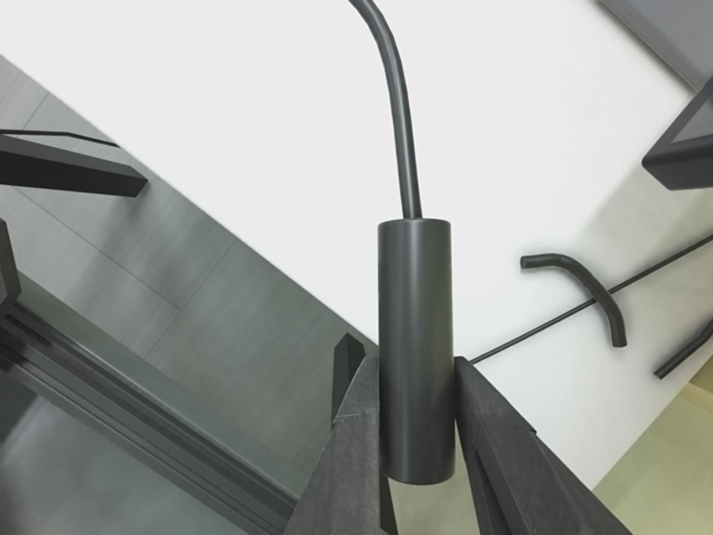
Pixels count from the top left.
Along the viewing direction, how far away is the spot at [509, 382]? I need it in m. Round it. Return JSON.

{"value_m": 0.26}

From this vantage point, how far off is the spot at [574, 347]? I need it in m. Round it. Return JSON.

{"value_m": 0.26}

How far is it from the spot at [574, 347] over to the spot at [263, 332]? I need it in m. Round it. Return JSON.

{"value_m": 0.82}

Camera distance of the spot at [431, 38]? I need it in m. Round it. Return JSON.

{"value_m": 0.23}

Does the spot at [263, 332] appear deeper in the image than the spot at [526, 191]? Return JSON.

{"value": true}

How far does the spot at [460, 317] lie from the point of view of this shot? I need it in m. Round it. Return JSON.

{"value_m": 0.25}

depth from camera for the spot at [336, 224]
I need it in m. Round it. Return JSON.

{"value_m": 0.24}

